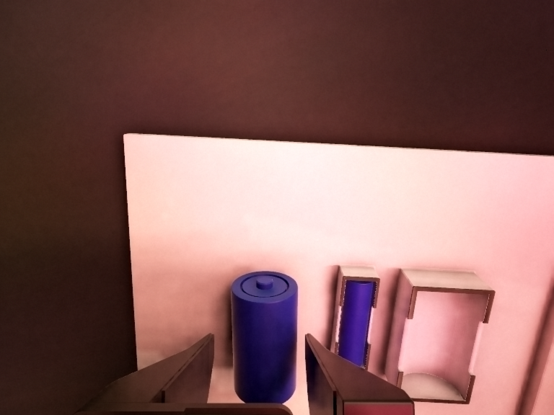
how far till the fingertips are even with the spot at pixel x=126, y=278
=> ~22 mm.
how far till the fingertips are even with the spot at pixel x=14, y=413
=> ~56 mm.
how far till the fingertips are even with the spot at pixel x=471, y=253
=> ~6 mm.
